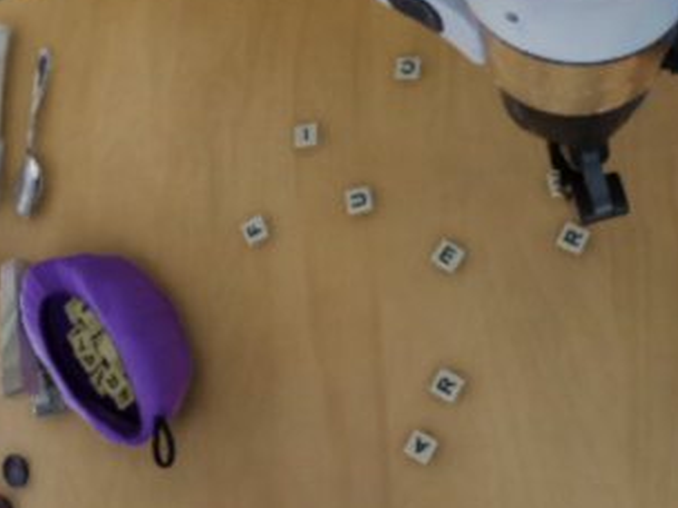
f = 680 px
<question>What's the depth of the purple pouch seen at (94, 281) in this frame?</question>
<answer>0.530 meters</answer>
<question>I'm trying to figure out if the spot at (335, 150) or the spot at (525, 404) is closer to the camera. Which?</question>
<answer>The spot at (525, 404)</answer>
<question>how far away is the spot at (148, 284) from the camera in this shot</question>
<answer>0.543 meters</answer>
